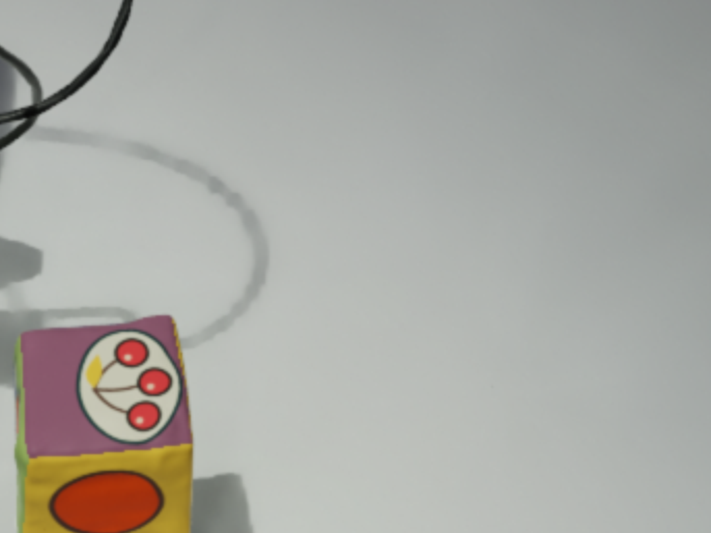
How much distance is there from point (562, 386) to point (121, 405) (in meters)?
0.321

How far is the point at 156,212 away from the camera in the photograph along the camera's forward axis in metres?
1.499

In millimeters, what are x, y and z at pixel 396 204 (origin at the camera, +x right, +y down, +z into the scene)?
(24, -36, 1517)

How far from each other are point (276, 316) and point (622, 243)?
0.685 ft

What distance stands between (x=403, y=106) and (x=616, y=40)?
0.150 metres

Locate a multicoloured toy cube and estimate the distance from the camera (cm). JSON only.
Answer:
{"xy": [121, 386], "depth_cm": 120.4}

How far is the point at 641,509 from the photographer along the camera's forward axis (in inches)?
54.23

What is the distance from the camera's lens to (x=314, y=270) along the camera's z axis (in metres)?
1.477

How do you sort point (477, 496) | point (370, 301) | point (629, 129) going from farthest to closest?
1. point (629, 129)
2. point (370, 301)
3. point (477, 496)

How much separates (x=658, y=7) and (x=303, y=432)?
417 mm

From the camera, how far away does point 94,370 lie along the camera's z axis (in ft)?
3.965

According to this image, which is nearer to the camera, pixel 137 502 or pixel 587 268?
pixel 137 502

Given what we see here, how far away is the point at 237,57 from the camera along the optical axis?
1.592 m

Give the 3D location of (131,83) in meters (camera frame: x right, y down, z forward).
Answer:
(-0.134, -0.109, 1.570)

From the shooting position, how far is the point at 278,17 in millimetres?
1618

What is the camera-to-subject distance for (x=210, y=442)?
4.555 ft

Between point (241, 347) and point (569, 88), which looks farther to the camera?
point (569, 88)

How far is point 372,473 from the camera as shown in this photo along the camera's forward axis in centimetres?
138.2
